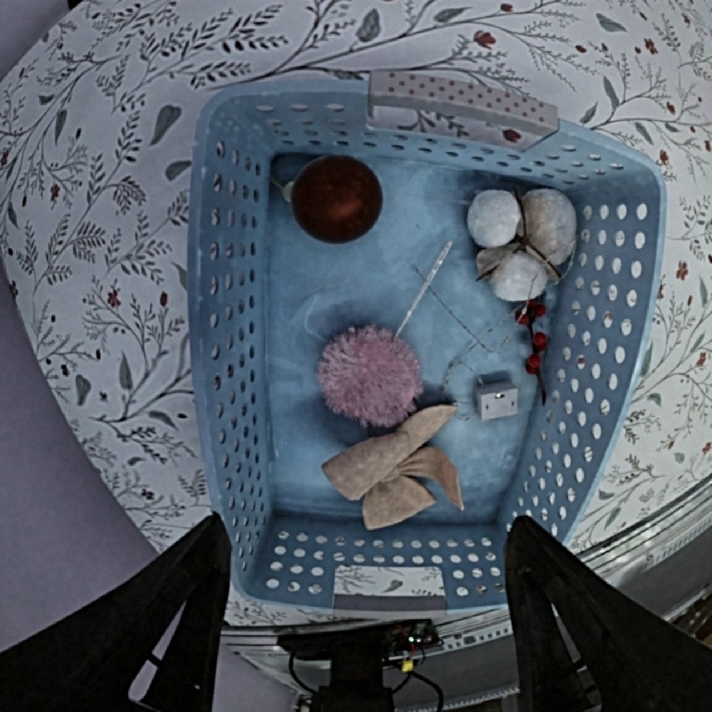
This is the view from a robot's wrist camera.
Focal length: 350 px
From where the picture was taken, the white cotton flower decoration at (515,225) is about 6.5 inches away.
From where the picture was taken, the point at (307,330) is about 8.5 inches away.
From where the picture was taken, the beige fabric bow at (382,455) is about 7.6 inches away.
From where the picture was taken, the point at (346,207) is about 5.9 inches away.
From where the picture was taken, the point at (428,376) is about 8.8 inches away.
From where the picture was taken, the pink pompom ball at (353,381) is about 7.2 inches away.
